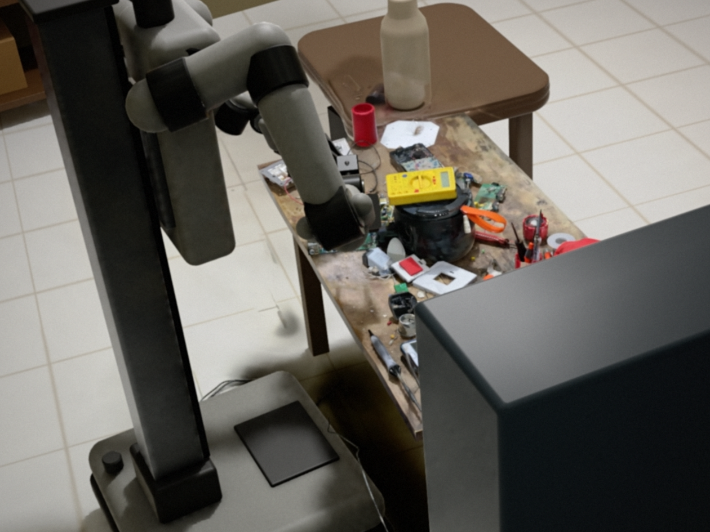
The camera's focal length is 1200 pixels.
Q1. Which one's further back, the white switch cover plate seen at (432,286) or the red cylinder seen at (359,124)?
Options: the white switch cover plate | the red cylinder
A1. the red cylinder

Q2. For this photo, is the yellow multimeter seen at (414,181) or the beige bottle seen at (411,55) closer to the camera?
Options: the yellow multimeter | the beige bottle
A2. the yellow multimeter

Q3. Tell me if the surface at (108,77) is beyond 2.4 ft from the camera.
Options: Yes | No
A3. Yes

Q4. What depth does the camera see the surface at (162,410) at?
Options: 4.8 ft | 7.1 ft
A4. 7.1 ft

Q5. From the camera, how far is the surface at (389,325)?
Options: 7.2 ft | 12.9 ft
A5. 7.2 ft

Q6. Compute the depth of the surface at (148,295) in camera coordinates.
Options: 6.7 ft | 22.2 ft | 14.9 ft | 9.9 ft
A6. 6.7 ft

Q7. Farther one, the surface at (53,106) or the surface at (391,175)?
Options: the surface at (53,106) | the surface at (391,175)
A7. the surface at (391,175)

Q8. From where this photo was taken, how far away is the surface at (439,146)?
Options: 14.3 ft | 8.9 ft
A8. 8.9 ft

